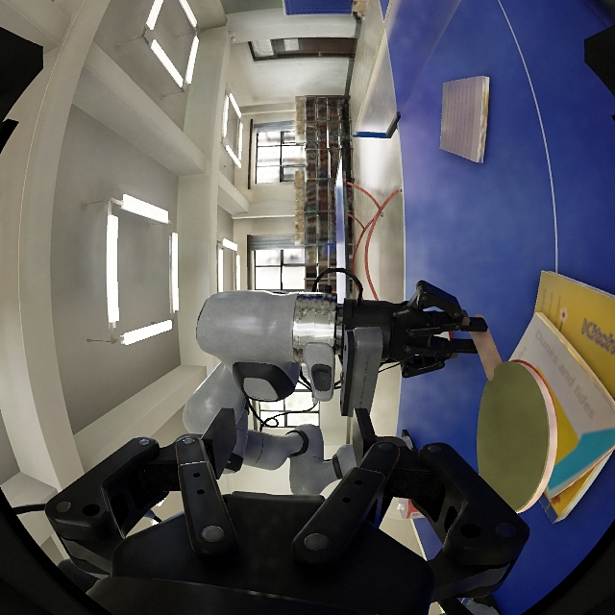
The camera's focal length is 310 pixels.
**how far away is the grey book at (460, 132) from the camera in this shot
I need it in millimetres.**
500 millimetres.

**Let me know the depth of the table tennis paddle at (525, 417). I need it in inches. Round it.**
8 inches.

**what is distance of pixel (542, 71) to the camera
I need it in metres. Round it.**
0.24 metres.

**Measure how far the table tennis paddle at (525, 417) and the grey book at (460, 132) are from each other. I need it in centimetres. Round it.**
55 centimetres.

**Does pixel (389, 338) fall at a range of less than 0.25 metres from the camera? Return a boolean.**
False

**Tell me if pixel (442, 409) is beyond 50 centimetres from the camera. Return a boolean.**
True

